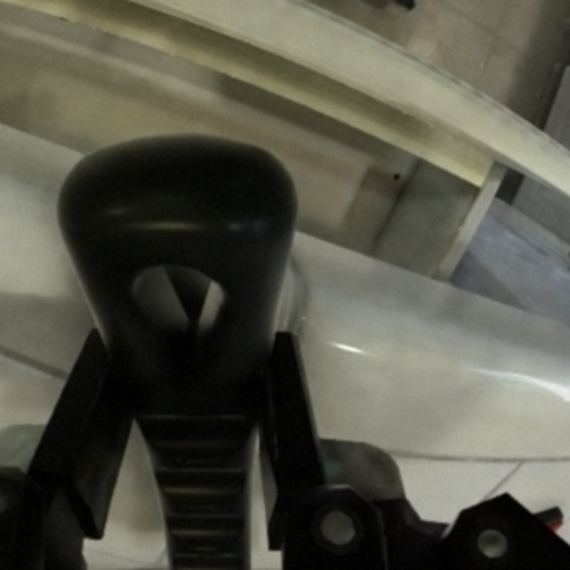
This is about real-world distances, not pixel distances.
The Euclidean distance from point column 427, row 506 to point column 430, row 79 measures 6.0in.
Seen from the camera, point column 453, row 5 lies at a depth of 33.0in.
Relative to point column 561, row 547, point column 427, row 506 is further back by 4.2in.
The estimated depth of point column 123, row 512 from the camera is 5.1in.
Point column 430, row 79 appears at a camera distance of 4.9in.
